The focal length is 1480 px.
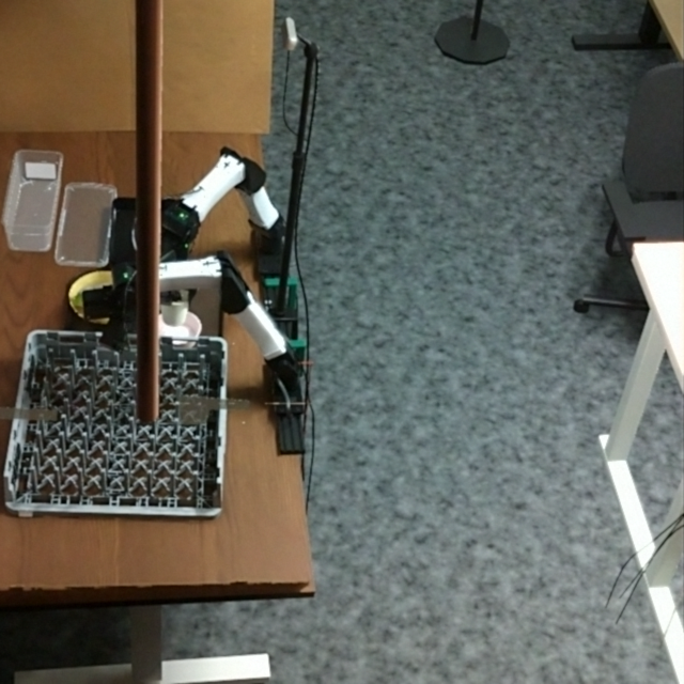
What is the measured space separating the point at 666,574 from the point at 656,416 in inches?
27.91

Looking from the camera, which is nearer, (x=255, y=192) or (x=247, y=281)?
(x=255, y=192)

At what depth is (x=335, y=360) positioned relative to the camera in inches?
191.34

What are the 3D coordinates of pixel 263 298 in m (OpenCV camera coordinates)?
(-0.209, -0.115, 3.946)

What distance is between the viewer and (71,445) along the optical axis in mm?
3554

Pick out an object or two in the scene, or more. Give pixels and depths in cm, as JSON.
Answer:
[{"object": "clear plastic bin", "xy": [34, 228], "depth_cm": 392.7}, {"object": "grey dishwasher rack", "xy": [36, 348], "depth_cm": 369.0}]

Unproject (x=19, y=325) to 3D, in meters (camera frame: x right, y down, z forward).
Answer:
(-0.830, -0.043, 3.812)

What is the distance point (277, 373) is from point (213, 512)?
0.412 metres

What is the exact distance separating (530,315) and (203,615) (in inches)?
64.58

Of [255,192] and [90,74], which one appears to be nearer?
[255,192]

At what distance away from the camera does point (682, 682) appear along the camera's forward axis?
160.85 inches

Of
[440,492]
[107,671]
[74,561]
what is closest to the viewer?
[74,561]

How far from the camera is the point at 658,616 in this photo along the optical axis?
4.232 metres

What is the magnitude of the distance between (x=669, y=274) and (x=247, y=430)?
1.310 metres

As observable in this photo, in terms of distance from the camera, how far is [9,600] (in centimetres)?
323.9

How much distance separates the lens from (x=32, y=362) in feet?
12.113

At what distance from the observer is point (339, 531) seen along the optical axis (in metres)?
4.380

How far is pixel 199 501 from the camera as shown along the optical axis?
136.03 inches
